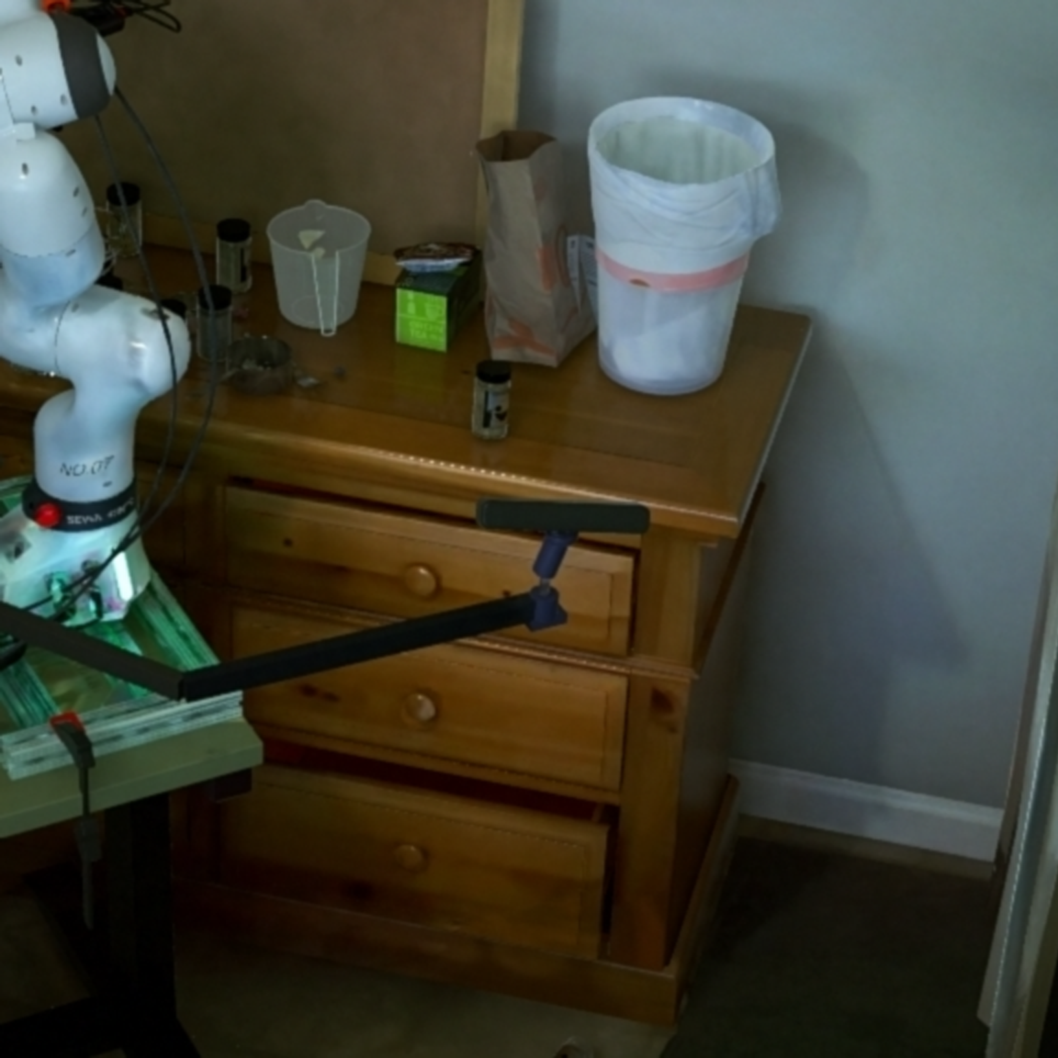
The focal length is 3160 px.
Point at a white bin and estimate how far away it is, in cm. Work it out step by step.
Pixel: (676, 171)
Opposite edges: (680, 97), (696, 391)
Size in the image = sqrt((696 - 680)^2 + (391 - 97)^2) = 294 px
Real size: about 37.4 cm
Distance = focal length * real size / size in the image = 3160 * 37.4 / 294 = 402.0 cm
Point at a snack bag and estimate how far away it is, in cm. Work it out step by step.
Pixel: (428, 252)
Opposite edges: (395, 257), (472, 257)
Size in the image = 472 - 395 = 77 px
Real size: about 10.5 cm
Distance = focal length * real size / size in the image = 3160 * 10.5 / 77 = 430.9 cm
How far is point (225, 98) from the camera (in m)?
4.143
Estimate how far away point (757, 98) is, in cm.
413.0
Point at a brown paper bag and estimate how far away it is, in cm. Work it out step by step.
Pixel: (533, 230)
Opposite edges: (530, 130), (542, 363)
Size in the image = sqrt((542 - 530)^2 + (363 - 130)^2) = 233 px
Real size: about 29.9 cm
Distance = focal length * real size / size in the image = 3160 * 29.9 / 233 = 405.5 cm
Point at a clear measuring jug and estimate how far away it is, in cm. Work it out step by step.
Pixel: (315, 298)
Opposite edges: (300, 324), (324, 202)
Size in the image = sqrt((324 - 300)^2 + (324 - 202)^2) = 124 px
Real size: about 17.0 cm
Distance = focal length * real size / size in the image = 3160 * 17.0 / 124 = 433.2 cm
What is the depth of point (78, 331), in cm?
347.1
